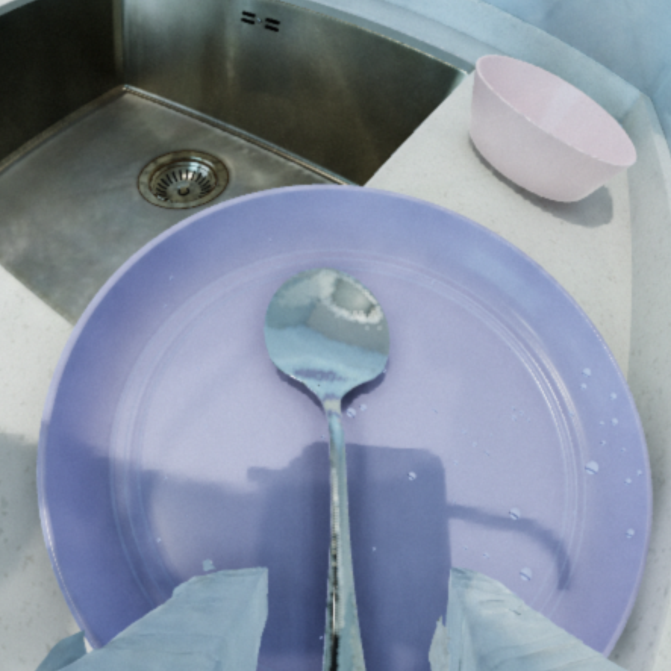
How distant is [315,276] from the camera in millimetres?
163

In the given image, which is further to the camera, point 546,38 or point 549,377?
point 546,38

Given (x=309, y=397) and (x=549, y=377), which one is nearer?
(x=309, y=397)

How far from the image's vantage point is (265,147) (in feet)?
1.783

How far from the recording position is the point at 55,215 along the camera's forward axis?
1.392 feet

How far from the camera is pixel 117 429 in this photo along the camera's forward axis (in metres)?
0.125

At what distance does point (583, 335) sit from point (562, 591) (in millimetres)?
100

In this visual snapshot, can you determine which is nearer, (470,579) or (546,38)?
(470,579)

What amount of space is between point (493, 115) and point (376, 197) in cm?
11.0

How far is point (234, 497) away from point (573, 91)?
13.10 inches

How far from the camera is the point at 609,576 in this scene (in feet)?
0.386

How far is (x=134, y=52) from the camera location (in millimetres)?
517

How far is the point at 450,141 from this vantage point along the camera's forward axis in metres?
0.260

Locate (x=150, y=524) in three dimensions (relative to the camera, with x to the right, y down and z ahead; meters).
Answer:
(-0.054, 0.055, 0.115)

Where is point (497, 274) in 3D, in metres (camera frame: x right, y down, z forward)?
(0.069, -0.026, 0.180)

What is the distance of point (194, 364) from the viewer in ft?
0.474

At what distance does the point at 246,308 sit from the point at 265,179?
39.7cm
